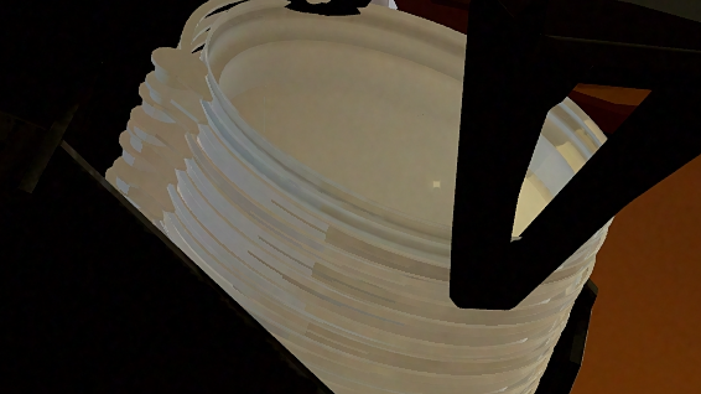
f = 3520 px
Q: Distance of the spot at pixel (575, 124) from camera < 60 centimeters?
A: No.
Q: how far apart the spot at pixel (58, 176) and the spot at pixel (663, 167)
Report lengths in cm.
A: Looks like 11.8 centimeters.
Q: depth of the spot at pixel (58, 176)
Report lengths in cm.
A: 68.7 centimeters or so.
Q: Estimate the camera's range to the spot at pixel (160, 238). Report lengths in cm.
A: 69.0 centimeters, roughly.
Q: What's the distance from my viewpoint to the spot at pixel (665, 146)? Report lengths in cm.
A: 67.8 centimeters, roughly.
